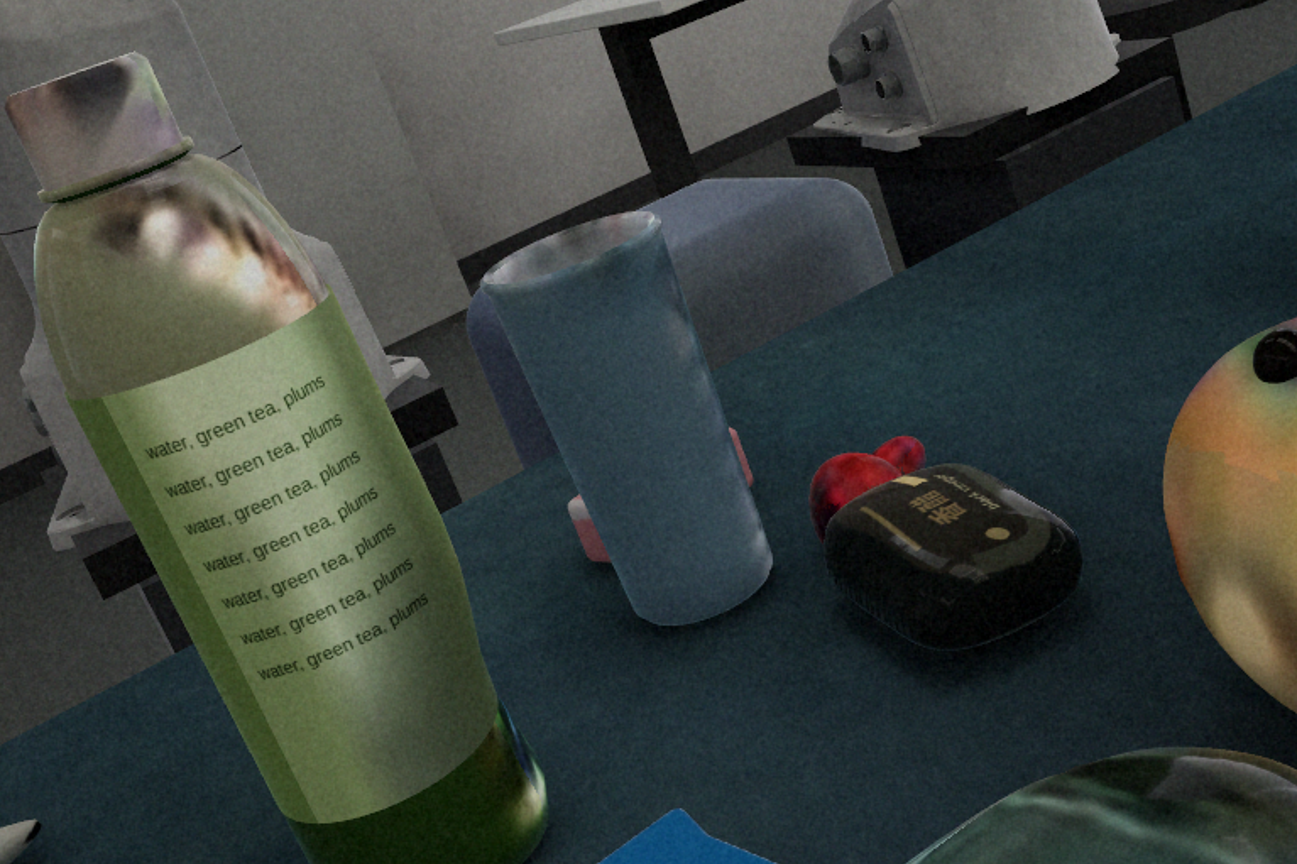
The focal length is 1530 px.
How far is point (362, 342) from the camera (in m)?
0.739
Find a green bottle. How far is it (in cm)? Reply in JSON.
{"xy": [235, 440], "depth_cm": 31.6}
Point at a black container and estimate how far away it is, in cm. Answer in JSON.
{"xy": [949, 553], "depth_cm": 38.7}
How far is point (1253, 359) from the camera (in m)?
0.316
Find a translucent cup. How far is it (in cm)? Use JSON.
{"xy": [682, 565], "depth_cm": 44.9}
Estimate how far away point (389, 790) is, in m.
0.343
